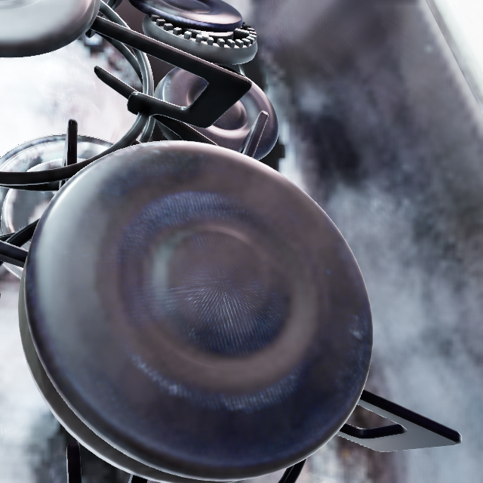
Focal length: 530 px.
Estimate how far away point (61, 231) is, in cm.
13.4
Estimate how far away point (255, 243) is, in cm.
15.9
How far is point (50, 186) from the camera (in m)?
0.26
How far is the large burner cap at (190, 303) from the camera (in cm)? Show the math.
Actual span ≈ 9.7 cm
Opposite edges: (67, 180), (328, 441)
Apparent span = sqrt((328 - 67)^2 + (441 - 180)^2) = 369 px
Distance = focal length * actual span / apparent span = 530 * 9.7 / 369 = 13.9 cm
